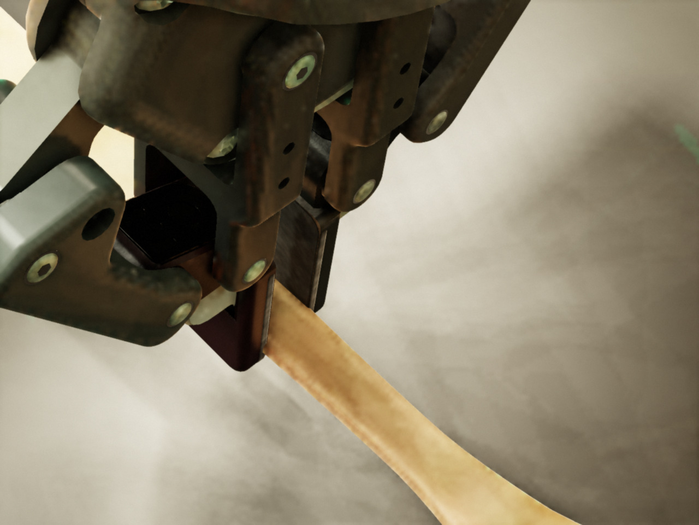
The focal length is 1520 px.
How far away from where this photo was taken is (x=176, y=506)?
309mm

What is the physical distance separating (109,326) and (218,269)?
0.031 m

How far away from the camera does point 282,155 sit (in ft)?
0.768

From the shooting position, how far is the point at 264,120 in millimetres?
223

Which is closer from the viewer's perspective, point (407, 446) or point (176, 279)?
point (176, 279)

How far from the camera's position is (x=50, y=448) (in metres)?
0.315

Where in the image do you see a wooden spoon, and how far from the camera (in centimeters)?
[314,361], 29.9 centimeters

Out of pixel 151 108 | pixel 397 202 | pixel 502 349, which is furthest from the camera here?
pixel 397 202

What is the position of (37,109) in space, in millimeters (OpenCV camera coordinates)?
(-43, -21, 209)

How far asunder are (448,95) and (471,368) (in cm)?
7.9

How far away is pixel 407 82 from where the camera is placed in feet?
0.820

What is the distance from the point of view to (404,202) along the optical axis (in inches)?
14.27

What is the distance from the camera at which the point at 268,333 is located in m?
0.302

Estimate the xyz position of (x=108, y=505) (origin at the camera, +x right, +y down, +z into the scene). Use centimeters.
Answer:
(-4.9, 4.9, 30.8)

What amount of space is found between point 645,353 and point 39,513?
0.137m

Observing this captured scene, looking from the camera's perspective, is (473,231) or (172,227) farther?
(473,231)

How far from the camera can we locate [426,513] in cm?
31.2

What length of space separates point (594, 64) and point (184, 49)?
21.1cm
